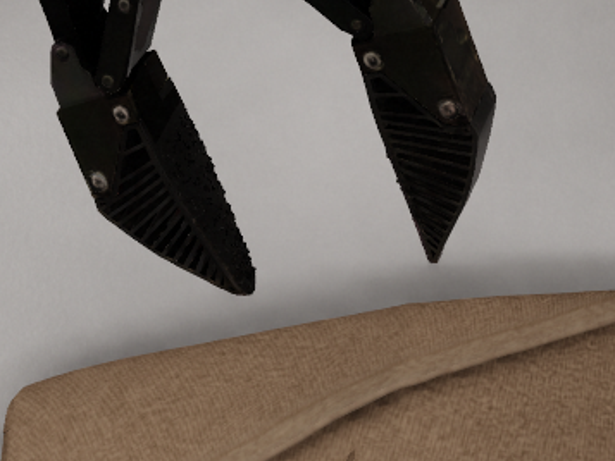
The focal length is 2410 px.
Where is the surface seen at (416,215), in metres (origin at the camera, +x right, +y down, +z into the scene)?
(0.031, -0.004, 0.684)

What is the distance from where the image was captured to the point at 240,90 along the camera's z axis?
3.103 feet

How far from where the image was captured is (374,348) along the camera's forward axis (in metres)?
0.847

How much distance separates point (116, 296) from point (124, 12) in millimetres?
255

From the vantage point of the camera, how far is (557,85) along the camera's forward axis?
942mm

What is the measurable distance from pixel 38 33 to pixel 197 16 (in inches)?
2.51

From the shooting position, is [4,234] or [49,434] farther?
[4,234]

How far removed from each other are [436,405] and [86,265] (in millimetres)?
157

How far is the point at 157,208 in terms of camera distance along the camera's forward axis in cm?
70.6

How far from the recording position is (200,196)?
71.2 cm

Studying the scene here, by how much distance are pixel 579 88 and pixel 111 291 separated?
199mm

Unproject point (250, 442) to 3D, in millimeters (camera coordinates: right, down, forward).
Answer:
(-20, 74, 835)

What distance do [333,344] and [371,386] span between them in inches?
0.91

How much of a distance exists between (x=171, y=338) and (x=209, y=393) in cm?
5.7

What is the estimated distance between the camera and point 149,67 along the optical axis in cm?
70.1

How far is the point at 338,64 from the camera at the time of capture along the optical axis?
0.949 m

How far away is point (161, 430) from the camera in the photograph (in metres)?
0.846

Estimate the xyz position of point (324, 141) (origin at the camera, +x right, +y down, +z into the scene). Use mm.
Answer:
(7, -34, 935)

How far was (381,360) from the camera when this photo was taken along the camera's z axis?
844 mm
